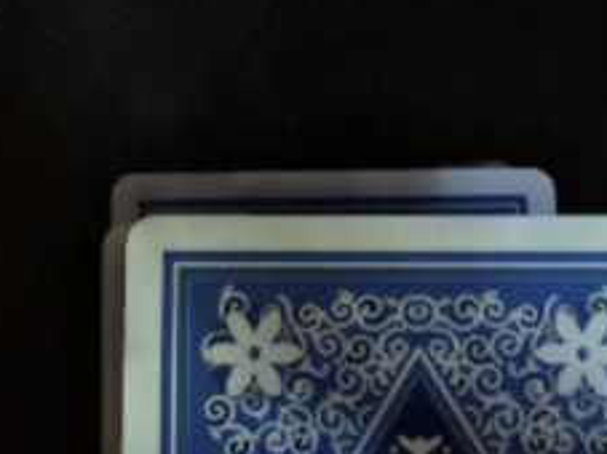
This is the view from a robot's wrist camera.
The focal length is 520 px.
Measure how much further back the spot at [434, 49] is relative to the spot at [485, 343].
Options: 9.7 cm | 6.8 cm | 3.4 cm | 4.8 cm
Answer: 3.4 cm
checking depth order, the spot at [164, 263] or the spot at [1, 110] nearer the camera?
Options: the spot at [164, 263] | the spot at [1, 110]
Answer: the spot at [164, 263]
Quick one: depth of the spot at [477, 113]?
Options: 9.0 cm | 13.3 cm
Answer: 9.0 cm
Roughly how far is the spot at [300, 297] from the spot at [477, 113] in the actual scene?
Options: 9.0 cm | 5.2 cm
Answer: 5.2 cm
Between the spot at [132, 57] and the spot at [300, 297], what's closest to the camera?
Options: the spot at [300, 297] | the spot at [132, 57]
Answer: the spot at [300, 297]
How far is the spot at [434, 49] located from the spot at [164, 263]?
Options: 6.1 cm | 3.1 cm | 1.6 cm
Answer: 6.1 cm
